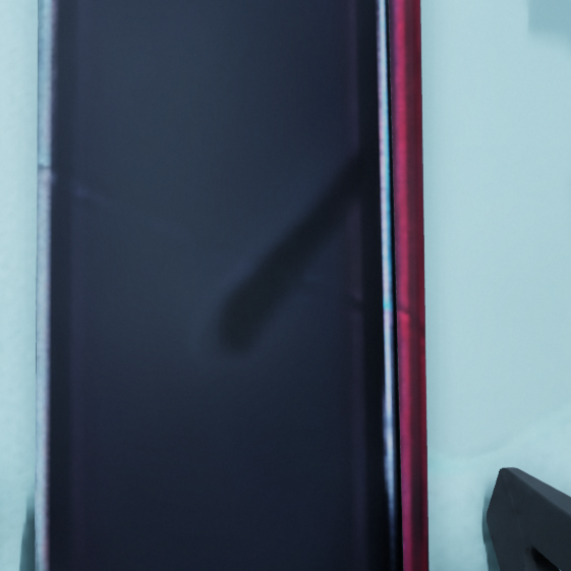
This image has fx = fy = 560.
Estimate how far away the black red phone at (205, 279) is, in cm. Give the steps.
Actual size ≈ 8.4 cm
Edges: (35, 279), (425, 279)
Size in pixels = 425 - 35 = 390 px
Depth = focal length * actual size / size in pixels = 560 * 8.4 / 390 = 12.1 cm
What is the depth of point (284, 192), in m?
0.12
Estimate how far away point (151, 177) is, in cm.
12.1
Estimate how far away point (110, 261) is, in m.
0.12
